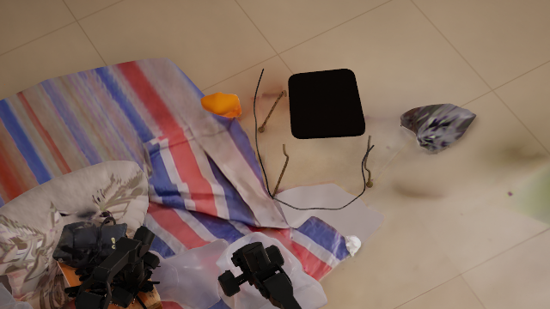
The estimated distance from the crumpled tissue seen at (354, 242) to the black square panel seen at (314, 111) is 0.5 m.
